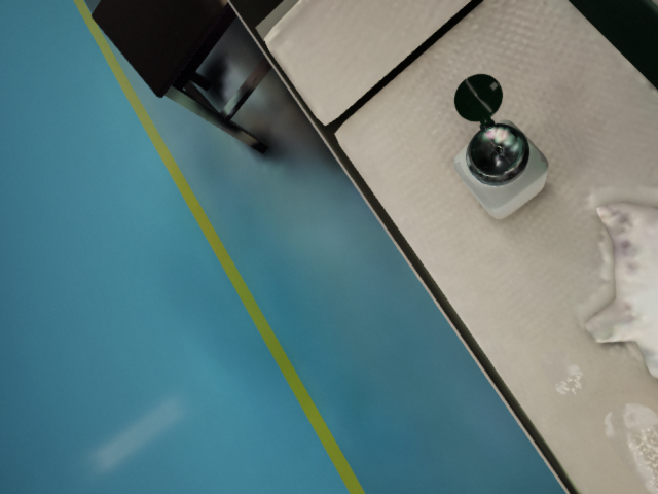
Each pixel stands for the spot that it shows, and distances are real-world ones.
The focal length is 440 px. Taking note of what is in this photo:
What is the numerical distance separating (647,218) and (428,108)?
0.227 metres

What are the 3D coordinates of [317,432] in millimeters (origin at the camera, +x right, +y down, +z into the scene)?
(-36, 568, 1345)

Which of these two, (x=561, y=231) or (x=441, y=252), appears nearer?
(x=561, y=231)

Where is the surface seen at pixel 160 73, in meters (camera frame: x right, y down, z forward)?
(-0.399, -0.411, 1.050)

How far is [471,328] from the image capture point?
0.435 m

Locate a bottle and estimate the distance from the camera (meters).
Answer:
(488,172), 0.317 meters

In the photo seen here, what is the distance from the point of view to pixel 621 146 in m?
0.391

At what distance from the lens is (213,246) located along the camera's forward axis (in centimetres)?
154.1

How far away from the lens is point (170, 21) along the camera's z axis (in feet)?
3.435

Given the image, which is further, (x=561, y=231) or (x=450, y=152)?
(x=450, y=152)

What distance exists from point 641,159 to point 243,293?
125.5cm

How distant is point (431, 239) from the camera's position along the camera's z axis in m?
0.456

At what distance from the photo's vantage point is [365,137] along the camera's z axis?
0.492m

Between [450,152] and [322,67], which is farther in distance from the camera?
[322,67]

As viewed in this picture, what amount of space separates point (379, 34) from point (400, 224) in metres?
0.204

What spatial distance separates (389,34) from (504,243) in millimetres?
249

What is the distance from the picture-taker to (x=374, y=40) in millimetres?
470

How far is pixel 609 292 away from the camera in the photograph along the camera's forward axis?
38.9 cm
